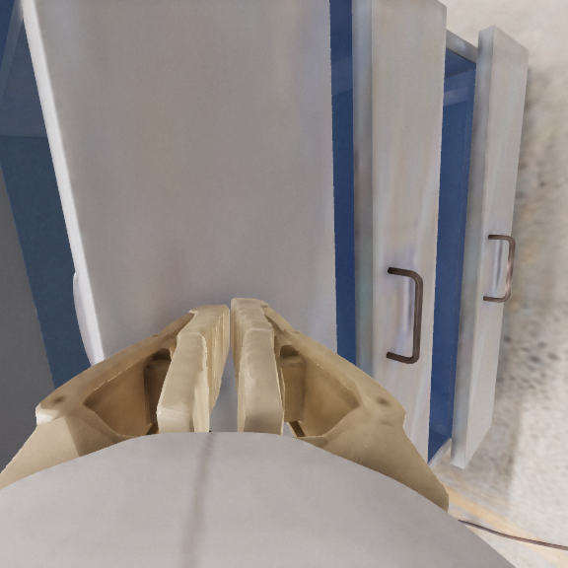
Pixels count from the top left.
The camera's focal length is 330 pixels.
The side-to-side move that centers the gripper on the point at x=365, y=299 is 13 cm right.
To be aimed dead at the point at x=328, y=57, I should move in my camera view up.
The horizontal offset in the image from the tool tip to the point at x=328, y=57 is 6 cm right.
The lateral move that lines the hand up with the point at x=396, y=97 is 15 cm right.
Measured along the approach axis, the fingertips are short of the point at x=396, y=97 by 20 cm.
Looking down the gripper's axis, the fingertips are behind the point at x=328, y=57 by 8 cm.
